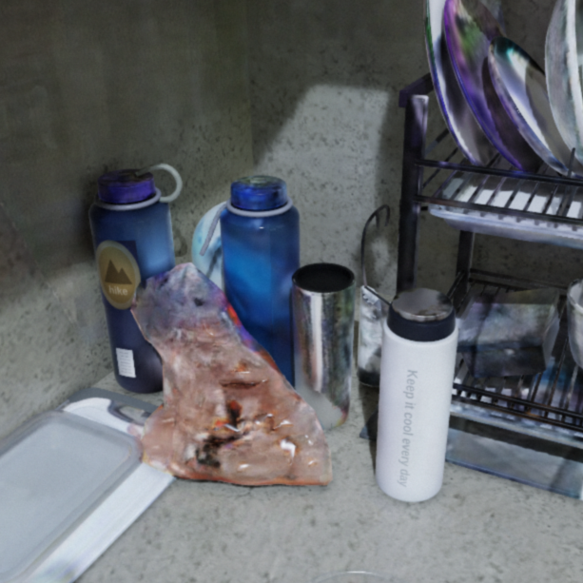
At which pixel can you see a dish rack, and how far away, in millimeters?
(412, 181), 722 millimeters

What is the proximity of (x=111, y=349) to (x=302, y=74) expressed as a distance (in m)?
0.485

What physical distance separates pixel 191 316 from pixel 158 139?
0.891ft

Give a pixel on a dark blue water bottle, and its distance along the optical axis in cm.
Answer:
(127,237), 84.7 cm

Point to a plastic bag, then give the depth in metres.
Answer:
[205, 371], 0.841 metres

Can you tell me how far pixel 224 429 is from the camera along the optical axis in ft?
2.633

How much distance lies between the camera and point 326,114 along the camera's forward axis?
110.3 centimetres

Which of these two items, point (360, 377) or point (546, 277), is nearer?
point (360, 377)

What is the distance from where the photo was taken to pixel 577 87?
66.3 centimetres

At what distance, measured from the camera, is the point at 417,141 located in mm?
702

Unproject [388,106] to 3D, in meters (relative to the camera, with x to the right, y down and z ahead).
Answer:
(0.136, -0.260, 1.049)

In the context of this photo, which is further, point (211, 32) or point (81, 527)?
point (211, 32)

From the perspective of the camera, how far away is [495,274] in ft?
3.374

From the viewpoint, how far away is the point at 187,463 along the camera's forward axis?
0.799 metres

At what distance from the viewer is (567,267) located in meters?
1.020

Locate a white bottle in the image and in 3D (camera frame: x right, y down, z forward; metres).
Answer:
(402, 454), at (0.112, 0.164, 0.753)

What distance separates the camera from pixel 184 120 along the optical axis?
1024mm

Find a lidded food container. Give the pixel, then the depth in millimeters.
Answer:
(30,467), 824 millimeters

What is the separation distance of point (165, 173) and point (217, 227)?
0.334 feet

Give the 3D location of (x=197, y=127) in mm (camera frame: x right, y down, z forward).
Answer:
(-133, -231, 1055)

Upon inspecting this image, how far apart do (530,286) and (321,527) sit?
497mm

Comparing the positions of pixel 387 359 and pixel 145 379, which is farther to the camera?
pixel 145 379
